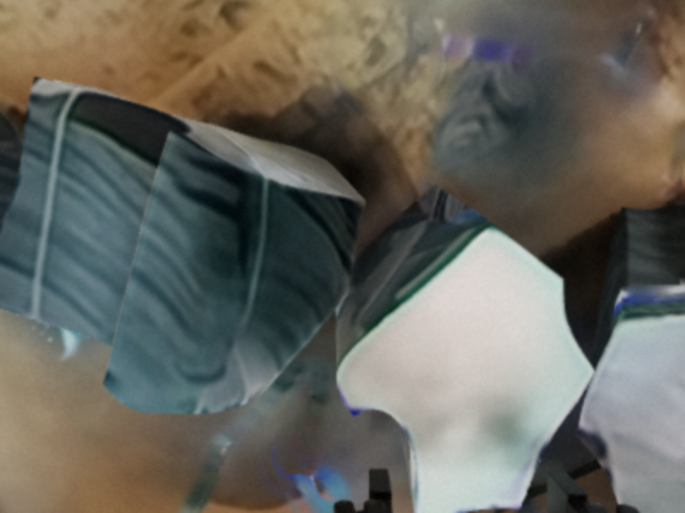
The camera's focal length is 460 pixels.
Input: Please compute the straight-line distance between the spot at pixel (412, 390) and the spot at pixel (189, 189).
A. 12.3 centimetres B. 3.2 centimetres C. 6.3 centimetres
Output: A.
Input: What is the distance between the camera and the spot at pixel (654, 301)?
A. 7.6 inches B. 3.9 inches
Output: A.
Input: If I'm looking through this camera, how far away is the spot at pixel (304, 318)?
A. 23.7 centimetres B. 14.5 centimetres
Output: A.
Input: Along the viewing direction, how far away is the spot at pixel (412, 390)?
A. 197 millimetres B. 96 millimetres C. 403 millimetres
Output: A.
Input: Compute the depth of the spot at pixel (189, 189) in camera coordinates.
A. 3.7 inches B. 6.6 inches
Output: B.
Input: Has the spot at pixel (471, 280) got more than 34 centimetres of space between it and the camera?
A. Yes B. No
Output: B.
